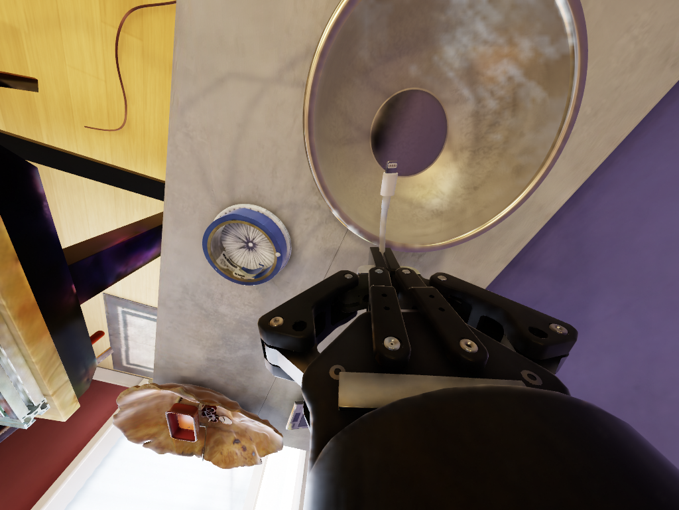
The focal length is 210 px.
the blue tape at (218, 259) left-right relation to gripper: left
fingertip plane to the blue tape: 8.3 cm
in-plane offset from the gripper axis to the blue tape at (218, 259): left 18.4 cm / down 4.2 cm
